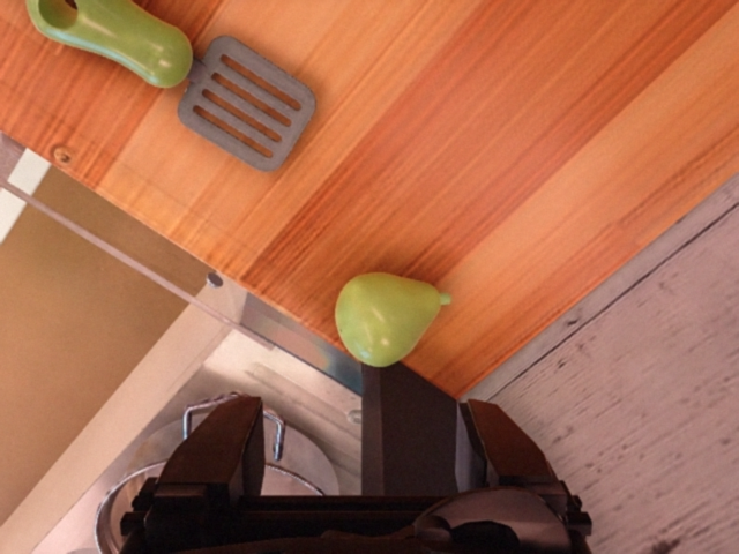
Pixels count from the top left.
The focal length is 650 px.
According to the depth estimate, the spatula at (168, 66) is 19 cm from the camera.
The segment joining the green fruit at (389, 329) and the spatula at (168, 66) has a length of 11 cm.
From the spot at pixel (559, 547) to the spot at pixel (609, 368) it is 11 cm.
